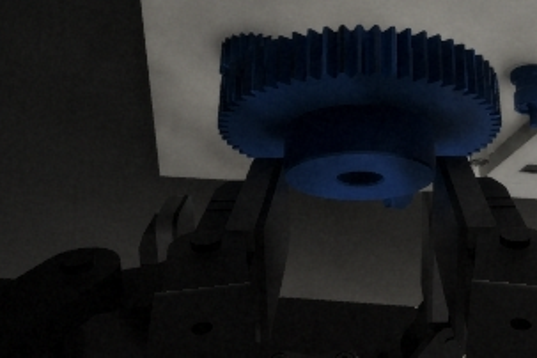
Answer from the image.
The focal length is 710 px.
the large blue gear at (302, 94) width (real): 6 centimeters.
